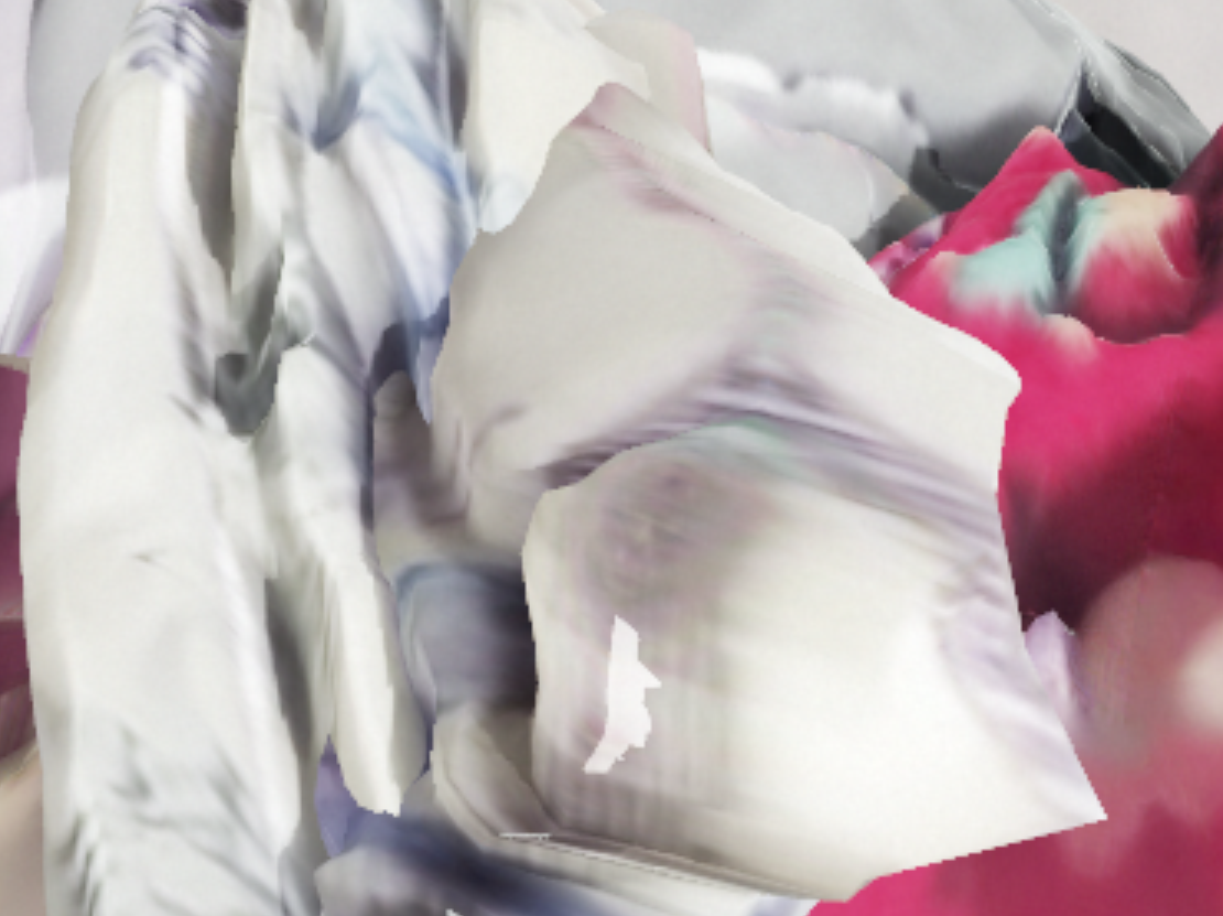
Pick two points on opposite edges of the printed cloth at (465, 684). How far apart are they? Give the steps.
Physical size ~ 6.4 cm
Edges: (33, 699), (1034, 666)
Size in the image = sqrt((1034 - 33)**2 + (699 - 666)**2) = 1002 px
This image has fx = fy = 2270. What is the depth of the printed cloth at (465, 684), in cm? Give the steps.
Distance from the camera = focal length * physical size / size in the image = 2270 * 6.4 / 1002 = 14.5 cm
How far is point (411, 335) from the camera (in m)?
0.166
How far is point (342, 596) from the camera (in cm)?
15.3
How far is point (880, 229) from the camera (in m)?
0.365
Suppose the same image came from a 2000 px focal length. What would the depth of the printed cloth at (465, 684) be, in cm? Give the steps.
Distance from the camera = focal length * physical size / size in the image = 2000 * 6.4 / 1002 = 12.8 cm
